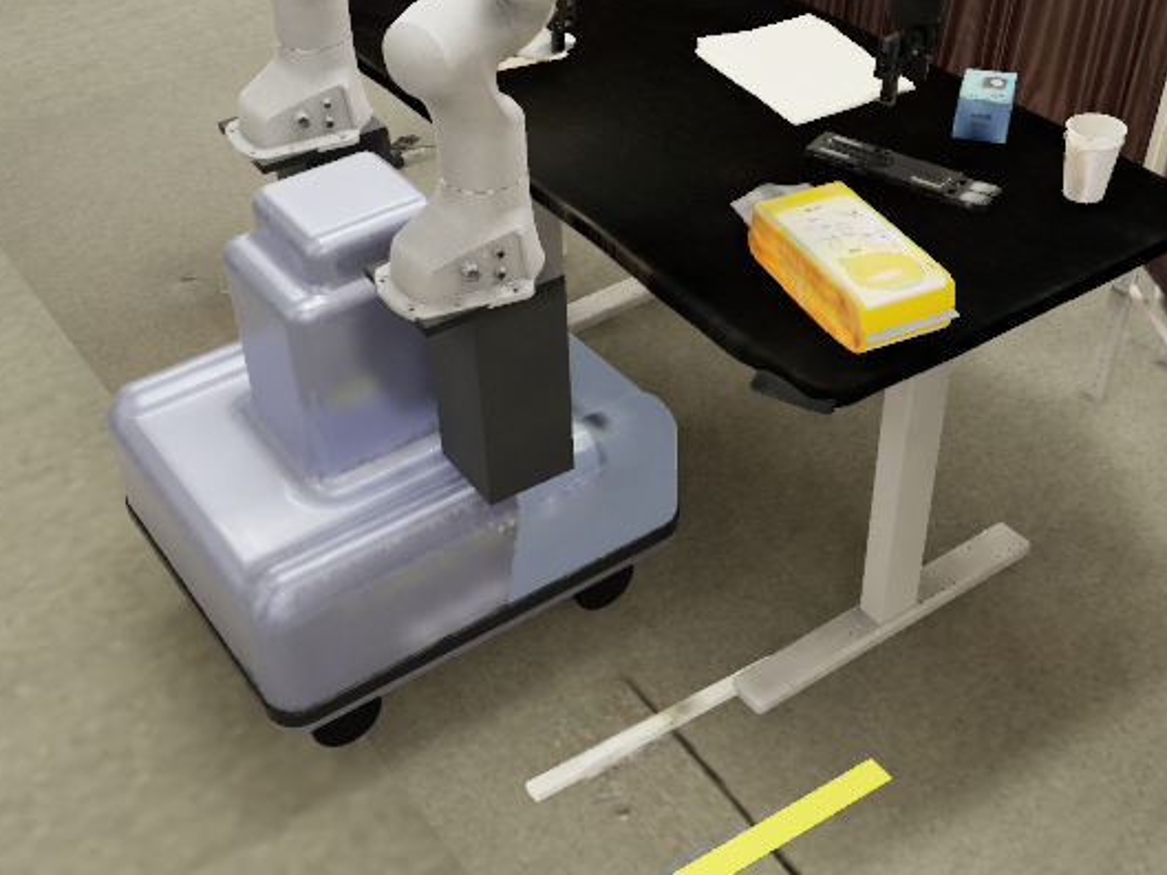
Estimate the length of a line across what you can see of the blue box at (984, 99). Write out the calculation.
Physical size: about 10.7 cm
Edges: (978, 141), (990, 70)
Apparent size = sqrt((990 - 978)^2 + (141 - 70)^2) = 72 px
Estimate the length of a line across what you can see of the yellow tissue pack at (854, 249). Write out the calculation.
Physical size: about 15.2 cm
Edges: (800, 304), (886, 218)
Apparent size = sqrt((886 - 800)^2 + (304 - 218)^2) = 122 px
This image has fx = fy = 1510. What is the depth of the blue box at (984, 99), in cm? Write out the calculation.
Distance = focal length * physical size / apparent size = 1510 * 10.7 / 72 = 224.4 cm
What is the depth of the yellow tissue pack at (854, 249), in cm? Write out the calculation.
Distance = focal length * physical size / apparent size = 1510 * 15.2 / 122 = 188.1 cm
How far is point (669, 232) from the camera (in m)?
2.021
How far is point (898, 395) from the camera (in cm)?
214.2
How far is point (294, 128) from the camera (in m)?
2.221
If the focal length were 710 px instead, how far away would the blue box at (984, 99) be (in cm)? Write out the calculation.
Distance = focal length * physical size / apparent size = 710 * 10.7 / 72 = 105.5 cm
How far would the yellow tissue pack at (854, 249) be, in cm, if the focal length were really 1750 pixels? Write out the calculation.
Distance = focal length * physical size / apparent size = 1750 * 15.2 / 122 = 218.0 cm
